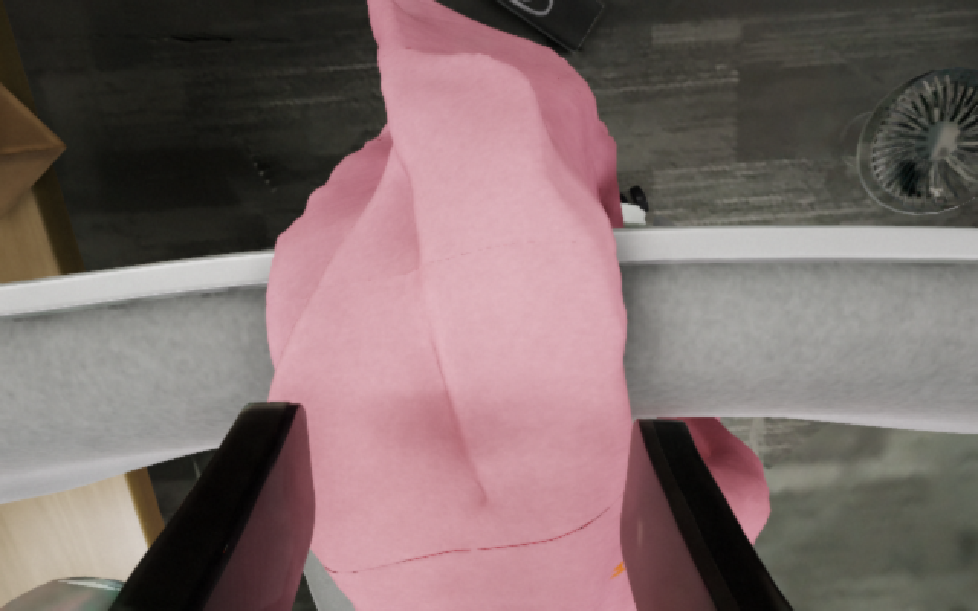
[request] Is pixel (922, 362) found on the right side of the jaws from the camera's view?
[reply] yes
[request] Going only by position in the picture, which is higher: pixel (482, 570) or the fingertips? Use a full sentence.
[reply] The fingertips are higher in the picture.
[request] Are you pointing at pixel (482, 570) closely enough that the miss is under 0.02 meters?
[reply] no
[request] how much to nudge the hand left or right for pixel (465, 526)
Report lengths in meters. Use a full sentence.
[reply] Centering the tool tip on pixel (465, 526) calls for a sideways translation of 0.002 meters to the left.
